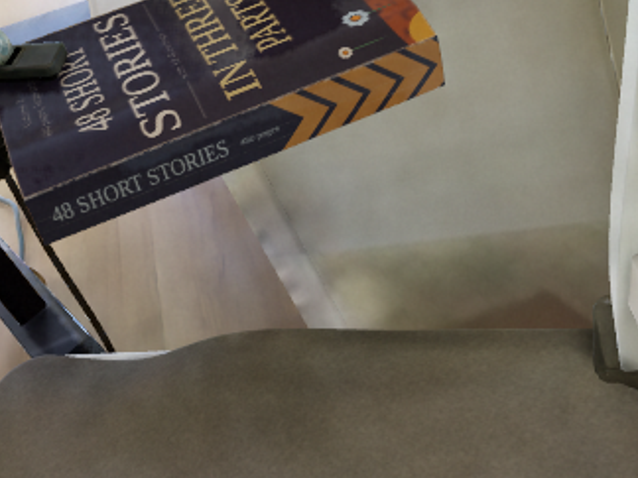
farther of the surface at <249, 303> and the surface at <386, 370> = the surface at <249, 303>
camera-to-surface at <152, 32> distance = 44.8 centimeters
the dark purple paperback @ <268, 52> distance from lens = 42.4 centimeters
estimated 3D distance, the surface at <111, 386> to the dark purple paperback @ <268, 52> = 23.7 centimeters
distance camera to the surface at <581, 323> = 81.5 centimeters
viewer distance to the surface at <111, 386> = 55.7 centimeters
lens-to-surface at <255, 278> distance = 132.3 centimeters
